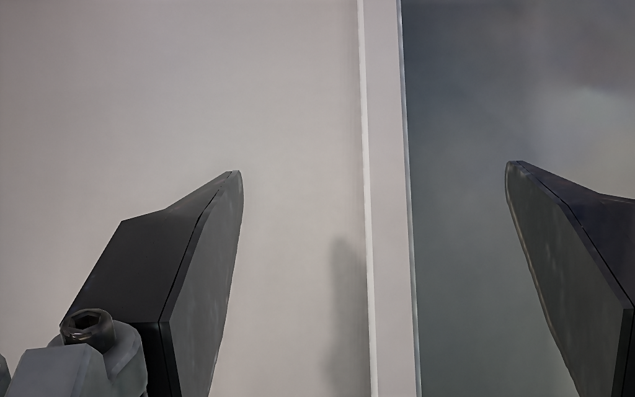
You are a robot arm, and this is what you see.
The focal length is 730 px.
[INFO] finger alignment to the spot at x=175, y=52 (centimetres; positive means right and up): -5, 1
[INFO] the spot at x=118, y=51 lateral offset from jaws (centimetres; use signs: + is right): -7
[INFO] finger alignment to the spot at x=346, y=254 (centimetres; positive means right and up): 0, -3
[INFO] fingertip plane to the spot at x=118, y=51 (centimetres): 7
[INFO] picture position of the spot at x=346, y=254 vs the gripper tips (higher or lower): lower
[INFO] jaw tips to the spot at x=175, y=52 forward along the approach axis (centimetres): 7
